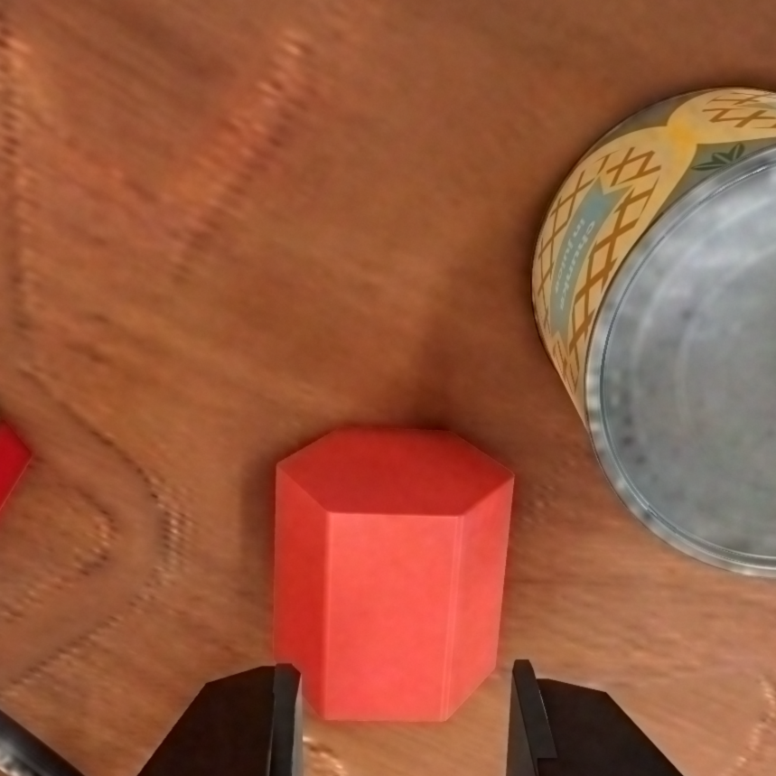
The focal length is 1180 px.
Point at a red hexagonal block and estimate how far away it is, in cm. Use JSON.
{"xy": [393, 641], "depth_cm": 19.7}
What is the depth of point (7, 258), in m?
0.21
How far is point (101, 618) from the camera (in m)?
0.24
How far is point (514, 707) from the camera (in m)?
0.13
